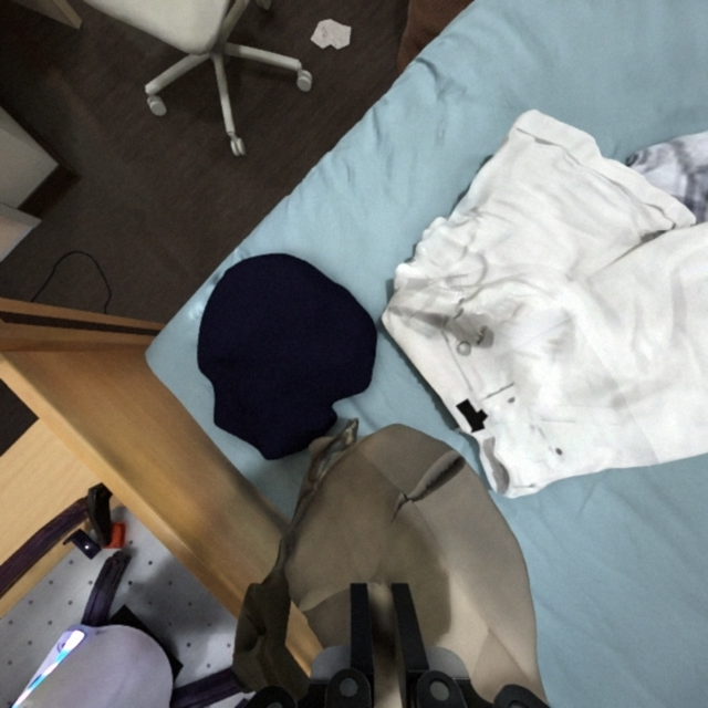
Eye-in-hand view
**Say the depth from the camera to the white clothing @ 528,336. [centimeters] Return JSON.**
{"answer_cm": 35.6}

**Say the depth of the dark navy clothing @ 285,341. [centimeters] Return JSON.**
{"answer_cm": 38.3}

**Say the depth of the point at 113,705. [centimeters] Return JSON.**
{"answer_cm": 32.9}

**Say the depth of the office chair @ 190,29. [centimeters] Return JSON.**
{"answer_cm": 85.2}

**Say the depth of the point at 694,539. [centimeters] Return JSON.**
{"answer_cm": 47.0}

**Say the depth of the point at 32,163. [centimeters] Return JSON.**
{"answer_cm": 113.5}

